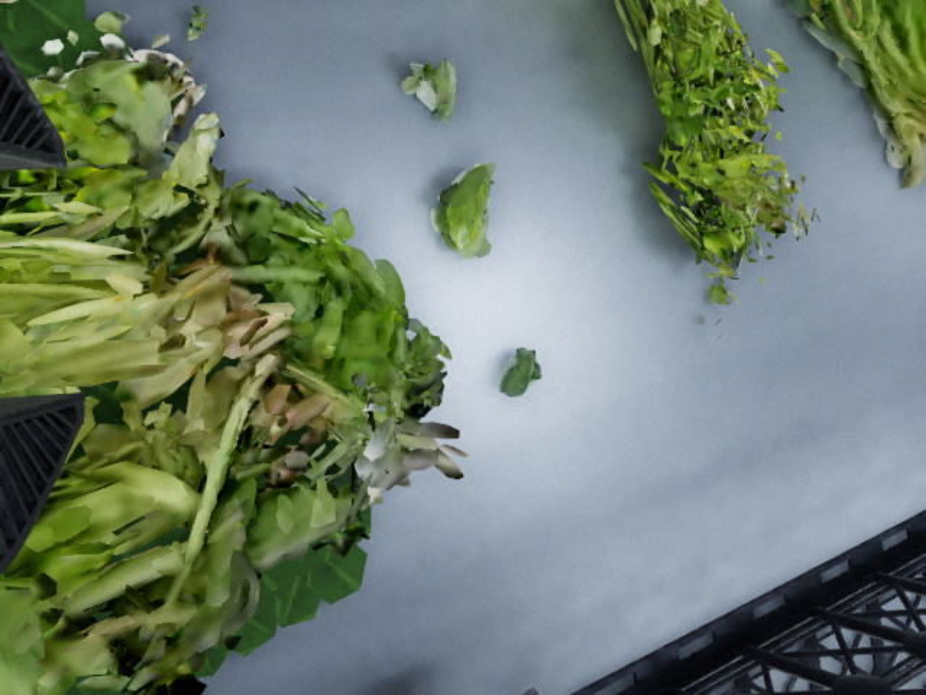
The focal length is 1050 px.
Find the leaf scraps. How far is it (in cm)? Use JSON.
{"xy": [440, 90], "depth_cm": 34.3}
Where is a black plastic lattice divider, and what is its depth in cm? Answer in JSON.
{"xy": [761, 634], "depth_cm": 43.9}
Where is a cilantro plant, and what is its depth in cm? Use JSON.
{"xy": [844, 41], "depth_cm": 44.2}
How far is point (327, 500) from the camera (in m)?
0.275
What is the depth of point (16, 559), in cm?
23.6
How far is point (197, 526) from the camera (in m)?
0.246
